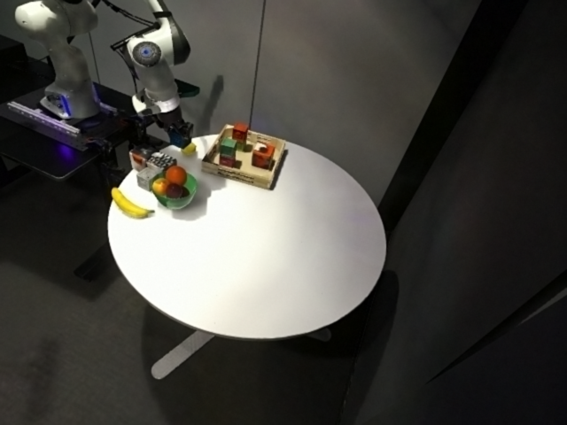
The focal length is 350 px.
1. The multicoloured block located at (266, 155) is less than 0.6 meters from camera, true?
No
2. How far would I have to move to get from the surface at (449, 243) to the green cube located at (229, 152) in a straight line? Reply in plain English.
Measured in 3D, the distance from the surface at (449, 243) to the green cube located at (229, 152) is 0.85 meters.
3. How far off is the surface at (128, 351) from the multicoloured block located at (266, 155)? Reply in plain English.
The distance separating the multicoloured block located at (266, 155) and the surface at (128, 351) is roughly 1.07 meters.
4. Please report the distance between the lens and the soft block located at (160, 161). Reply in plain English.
The camera is separated from the soft block located at (160, 161) by 1.26 meters.
